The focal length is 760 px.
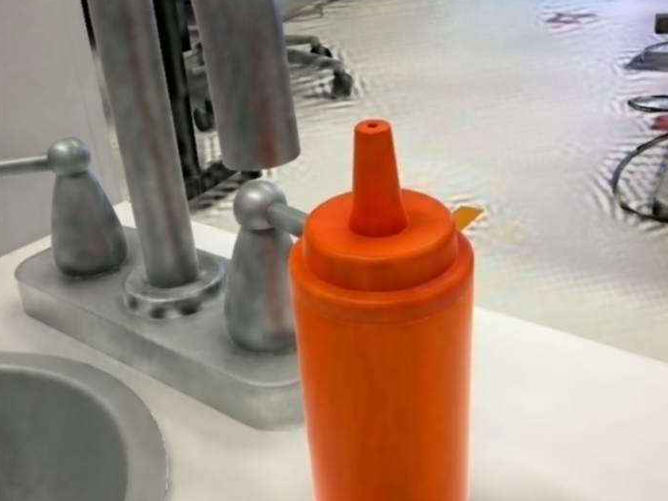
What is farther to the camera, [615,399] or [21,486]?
[21,486]

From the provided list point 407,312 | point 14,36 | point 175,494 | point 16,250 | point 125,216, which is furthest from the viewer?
point 125,216

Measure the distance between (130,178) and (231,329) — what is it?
0.203 ft

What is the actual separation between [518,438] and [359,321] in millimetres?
110

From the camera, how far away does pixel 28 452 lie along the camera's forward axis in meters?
0.272

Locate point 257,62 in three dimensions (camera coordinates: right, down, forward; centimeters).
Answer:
(-1.7, -4.1, 16.7)

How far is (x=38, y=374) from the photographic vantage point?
26.3 centimetres

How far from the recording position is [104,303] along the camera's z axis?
0.278 metres

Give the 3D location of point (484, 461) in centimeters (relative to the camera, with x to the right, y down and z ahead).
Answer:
(4.2, 5.9, 21.5)

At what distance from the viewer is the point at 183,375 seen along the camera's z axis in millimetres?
247

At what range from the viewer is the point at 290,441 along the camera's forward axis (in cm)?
22.7

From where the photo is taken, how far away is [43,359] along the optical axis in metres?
0.269

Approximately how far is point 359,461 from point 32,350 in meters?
0.175

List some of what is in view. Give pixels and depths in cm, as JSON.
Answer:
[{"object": "ketchup bottle", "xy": [416, 418], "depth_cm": 14.5}, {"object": "faucet handle", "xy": [105, 248], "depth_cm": 29.5}]

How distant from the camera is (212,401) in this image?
242 millimetres

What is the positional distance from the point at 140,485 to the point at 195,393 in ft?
0.139

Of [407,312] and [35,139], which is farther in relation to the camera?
[35,139]

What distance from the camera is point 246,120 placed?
172 millimetres
